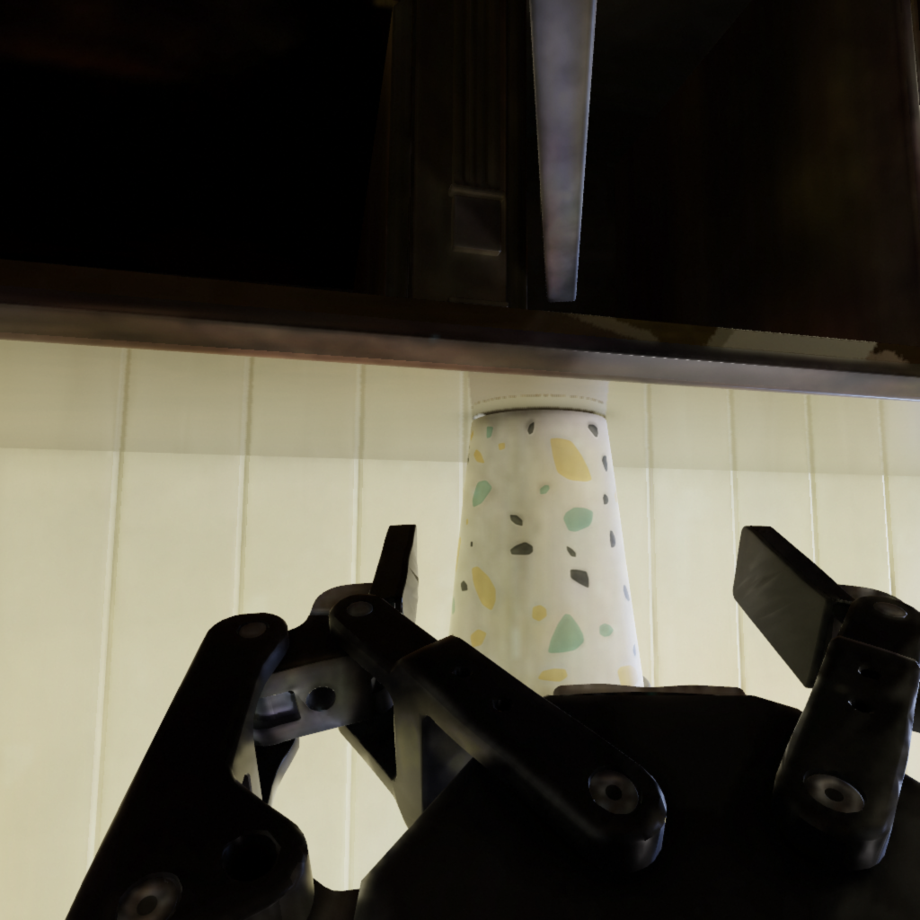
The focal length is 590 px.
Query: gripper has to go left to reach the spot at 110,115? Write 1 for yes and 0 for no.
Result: 1
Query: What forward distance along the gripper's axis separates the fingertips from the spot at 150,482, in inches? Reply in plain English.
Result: The approach depth from the fingertips to the spot at 150,482 is about 9.4 inches.
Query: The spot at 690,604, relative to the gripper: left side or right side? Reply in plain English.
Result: From the hand's current position, the spot at 690,604 is to the right.
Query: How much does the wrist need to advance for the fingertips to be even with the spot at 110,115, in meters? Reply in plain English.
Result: Counting only the direction the gripper points, the spot at 110,115 is ahead of the jaw tips by 0.119 meters.
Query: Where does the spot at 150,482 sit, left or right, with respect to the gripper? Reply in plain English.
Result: The side of the gripper that the spot at 150,482 is on is the left.
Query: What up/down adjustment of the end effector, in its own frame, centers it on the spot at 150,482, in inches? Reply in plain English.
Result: For the arm to point straight at the spot at 150,482, its up/down shift in the gripper's own frame is 2.9 inches down.
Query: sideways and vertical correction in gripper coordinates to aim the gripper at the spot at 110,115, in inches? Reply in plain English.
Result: Aligning the claw with the spot at 110,115 in the gripper's frame takes 6.9 inches left and 5.2 inches up.
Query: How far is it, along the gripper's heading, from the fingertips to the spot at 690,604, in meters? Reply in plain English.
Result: The approach-axis offset between the TCP and the spot at 690,604 is 0.290 meters.
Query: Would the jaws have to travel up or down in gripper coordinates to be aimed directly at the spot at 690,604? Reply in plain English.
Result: To aim directly at the spot at 690,604, the end effector must shift, in its own frame, down.
